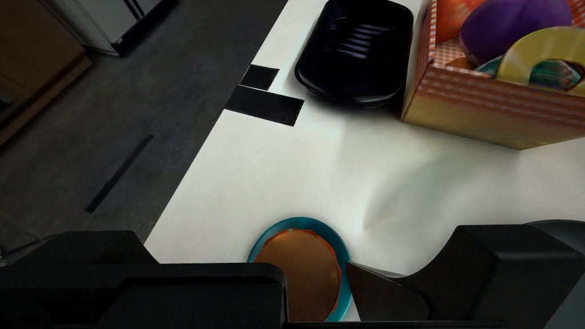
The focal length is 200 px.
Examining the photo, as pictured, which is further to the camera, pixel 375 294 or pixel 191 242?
pixel 191 242

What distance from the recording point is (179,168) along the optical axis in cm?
109.4

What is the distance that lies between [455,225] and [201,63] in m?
1.725

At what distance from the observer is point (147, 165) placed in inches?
43.64

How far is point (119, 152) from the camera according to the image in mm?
1150

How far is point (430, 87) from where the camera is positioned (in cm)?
19.8

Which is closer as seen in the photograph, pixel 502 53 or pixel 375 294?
pixel 375 294

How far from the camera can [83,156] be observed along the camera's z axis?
1144 millimetres

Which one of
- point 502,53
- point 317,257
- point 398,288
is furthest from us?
point 502,53

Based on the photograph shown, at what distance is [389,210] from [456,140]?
13.6cm

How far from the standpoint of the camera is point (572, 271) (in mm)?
42

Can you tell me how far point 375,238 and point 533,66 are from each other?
191 mm

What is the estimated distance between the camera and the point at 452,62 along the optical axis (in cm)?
25.1

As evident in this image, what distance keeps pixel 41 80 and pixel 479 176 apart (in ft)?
6.838

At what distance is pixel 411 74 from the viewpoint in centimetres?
25.7

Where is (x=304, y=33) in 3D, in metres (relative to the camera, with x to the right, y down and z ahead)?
(0.022, -0.238, 0.363)

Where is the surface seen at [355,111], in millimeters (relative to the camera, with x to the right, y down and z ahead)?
(87, -74, 279)

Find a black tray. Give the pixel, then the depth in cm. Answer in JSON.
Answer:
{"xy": [368, 33], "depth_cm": 35.3}
